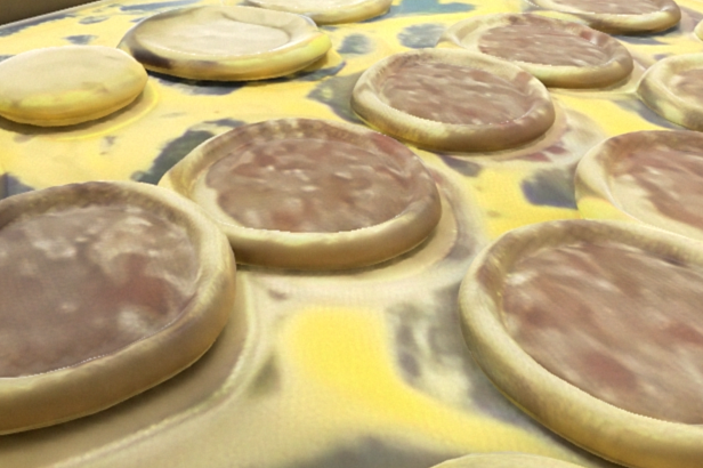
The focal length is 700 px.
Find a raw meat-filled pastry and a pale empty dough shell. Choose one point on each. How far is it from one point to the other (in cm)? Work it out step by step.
Raw meat-filled pastry: at (565, 50), depth ≈ 38.6 cm
Pale empty dough shell: at (242, 42), depth ≈ 39.1 cm
Gap in the image plane ≈ 17.9 cm
Depth gap = 39.1 - 38.6 = 0.5 cm
Straight-line distance = √(gap in the image plane² + depth gap²) = √(17.9² + 0.5²) = 17.9 cm
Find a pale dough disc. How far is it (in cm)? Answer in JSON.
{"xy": [105, 74], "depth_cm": 32.4}
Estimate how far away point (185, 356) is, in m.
0.18
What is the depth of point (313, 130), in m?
0.30
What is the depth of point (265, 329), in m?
0.20
